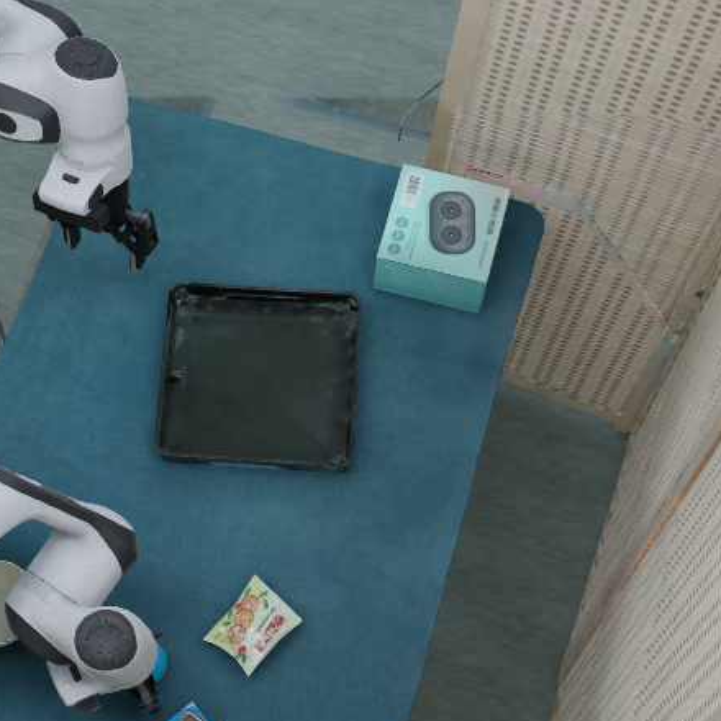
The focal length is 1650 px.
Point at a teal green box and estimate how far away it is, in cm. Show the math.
Location: (457, 223)
Opposite edges: (425, 299), (456, 175)
Span in pixels = √((456 − 425)² + (299 − 175)²) = 128 px
Actual span ≈ 19.0 cm
Depth = focal length × actual span / span in pixels = 1650 × 19.0 / 128 = 244.9 cm
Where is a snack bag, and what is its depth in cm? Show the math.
Location: (249, 618)
Opposite edges: (226, 651), (278, 598)
Span in pixels = √((278 − 226)² + (651 − 598)²) = 74 px
Actual span ≈ 10.2 cm
Depth = focal length × actual span / span in pixels = 1650 × 10.2 / 74 = 227.4 cm
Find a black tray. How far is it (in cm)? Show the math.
Location: (246, 376)
Opposite edges: (160, 371), (356, 383)
Span in pixels = √((356 − 160)² + (383 − 371)²) = 196 px
Actual span ≈ 28.6 cm
Depth = focal length × actual span / span in pixels = 1650 × 28.6 / 196 = 240.8 cm
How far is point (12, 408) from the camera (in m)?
2.37
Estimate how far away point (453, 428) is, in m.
2.39
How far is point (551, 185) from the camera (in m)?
2.60
